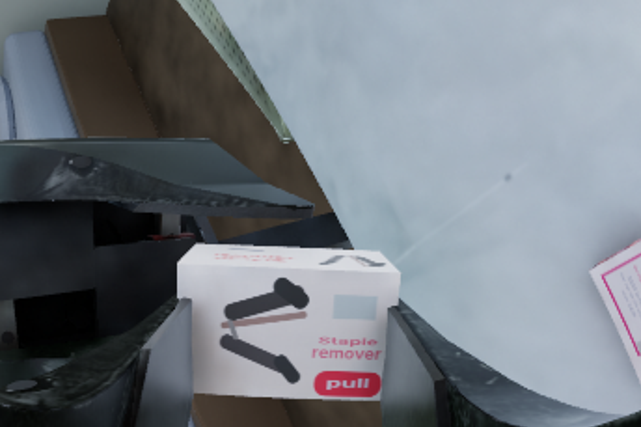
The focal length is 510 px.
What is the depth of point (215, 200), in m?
0.162
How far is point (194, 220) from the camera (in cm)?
53.9
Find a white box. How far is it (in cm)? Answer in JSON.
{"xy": [327, 347], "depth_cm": 13.4}
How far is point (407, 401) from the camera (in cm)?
10.6
